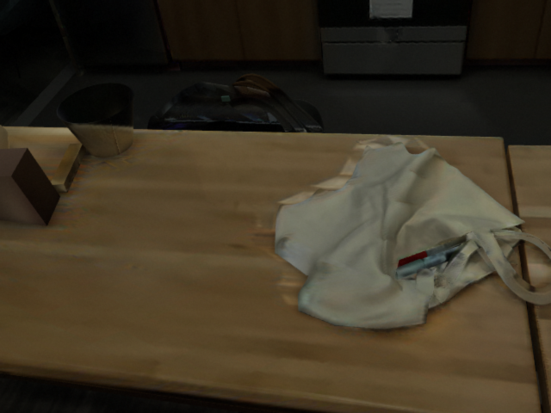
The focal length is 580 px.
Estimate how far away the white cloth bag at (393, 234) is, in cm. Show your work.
Actual size ≈ 38.3 cm
Edge pixels: (275, 253), (515, 215)
Size in pixels = sqrt((515 - 275)^2 + (253 - 215)^2) = 243 px
Depth = focal length * actual size / size in pixels = 580 * 38.3 / 243 = 91.4 cm
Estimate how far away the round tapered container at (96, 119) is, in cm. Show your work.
Actual size ≈ 16.3 cm
Edge pixels: (95, 84), (95, 156)
Size in pixels = 156 - 84 = 72 px
Depth = focal length * actual size / size in pixels = 580 * 16.3 / 72 = 131.3 cm
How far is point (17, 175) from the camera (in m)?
1.042
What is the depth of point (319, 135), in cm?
120.8
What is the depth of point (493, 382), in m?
0.747
